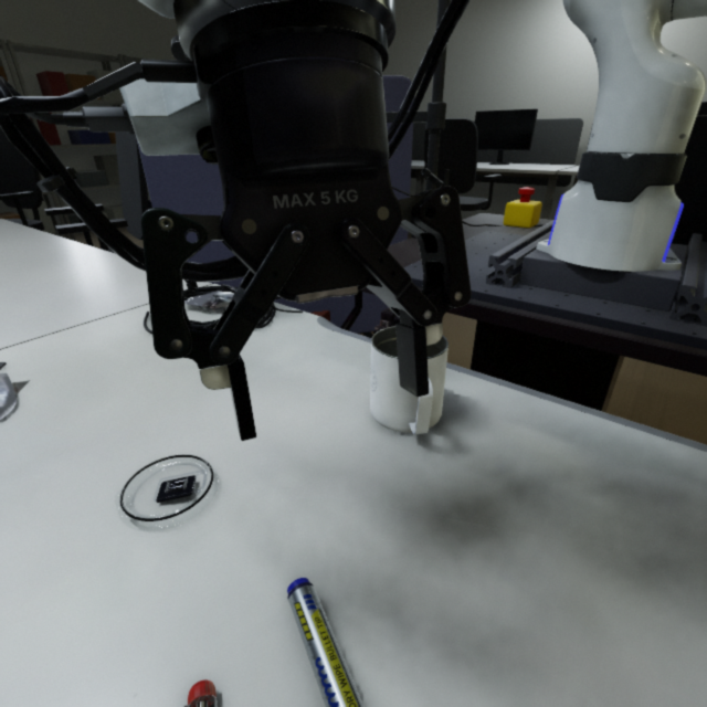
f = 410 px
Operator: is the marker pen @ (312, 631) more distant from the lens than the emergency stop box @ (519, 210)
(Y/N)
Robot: N
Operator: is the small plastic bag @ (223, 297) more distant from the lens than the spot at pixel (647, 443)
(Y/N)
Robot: Y
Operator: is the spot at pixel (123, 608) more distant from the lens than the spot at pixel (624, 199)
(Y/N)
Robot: N
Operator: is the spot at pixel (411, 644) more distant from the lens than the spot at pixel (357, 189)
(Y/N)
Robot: Y
